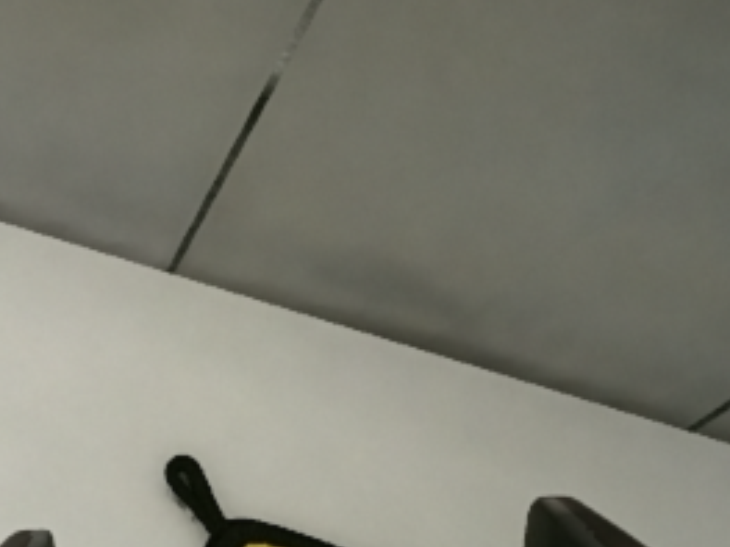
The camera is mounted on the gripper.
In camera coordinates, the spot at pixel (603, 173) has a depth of 50 cm.
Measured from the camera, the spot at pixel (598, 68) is 44 cm away.
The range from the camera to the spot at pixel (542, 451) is 57 cm.
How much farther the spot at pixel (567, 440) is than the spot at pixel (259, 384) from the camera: 10 cm.
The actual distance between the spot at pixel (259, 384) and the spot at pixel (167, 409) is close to 6 cm.
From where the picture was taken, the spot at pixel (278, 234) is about 51 cm away.
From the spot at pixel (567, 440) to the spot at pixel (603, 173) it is 18 cm.
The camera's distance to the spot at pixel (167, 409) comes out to 45 cm.
